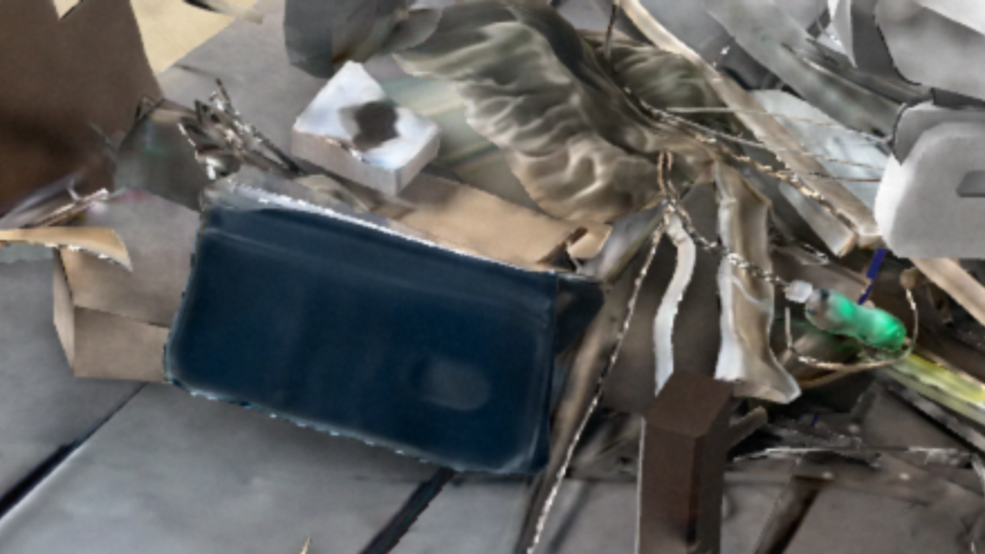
The distance between the lens and the white box @ (355, 140) is 118.3 cm.
The distance between the lens and the cardboard box @ (140, 241) is 105.9 cm.
The distance between the lens and the dark blue case @ (292, 306) is 101.7 cm.
